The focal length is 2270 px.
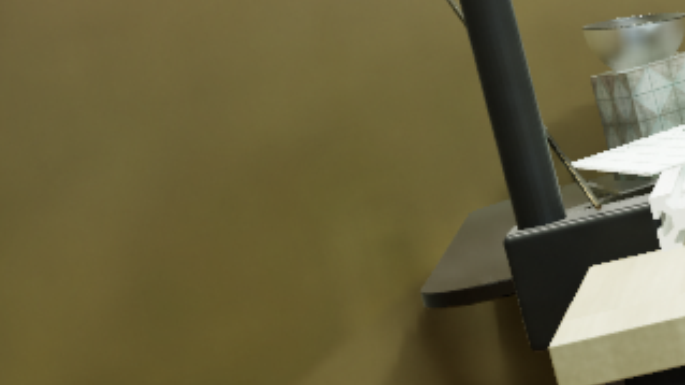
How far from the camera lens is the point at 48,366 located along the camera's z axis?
2.945 m

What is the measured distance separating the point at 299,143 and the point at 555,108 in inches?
12.80

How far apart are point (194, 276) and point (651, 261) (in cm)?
145.2

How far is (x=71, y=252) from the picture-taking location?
2.926 meters

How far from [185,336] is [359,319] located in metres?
0.227

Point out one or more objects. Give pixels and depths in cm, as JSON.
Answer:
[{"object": "silver bowl", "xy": [613, 37], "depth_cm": 261.2}]

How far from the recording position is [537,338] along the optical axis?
5.191ft

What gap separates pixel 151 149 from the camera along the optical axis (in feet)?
9.511

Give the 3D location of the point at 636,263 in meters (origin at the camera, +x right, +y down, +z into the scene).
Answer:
(0.198, 0.048, 1.522)

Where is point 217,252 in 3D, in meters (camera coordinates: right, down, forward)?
(-0.159, 0.077, 2.901)

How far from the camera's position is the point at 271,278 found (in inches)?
114.00

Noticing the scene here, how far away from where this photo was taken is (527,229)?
62.58 inches

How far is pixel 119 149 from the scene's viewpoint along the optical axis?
2.904m

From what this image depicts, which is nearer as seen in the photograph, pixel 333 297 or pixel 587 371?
pixel 587 371

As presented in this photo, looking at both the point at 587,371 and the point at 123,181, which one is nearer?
the point at 587,371

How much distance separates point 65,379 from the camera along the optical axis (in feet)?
9.660

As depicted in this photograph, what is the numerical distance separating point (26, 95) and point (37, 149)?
0.070m
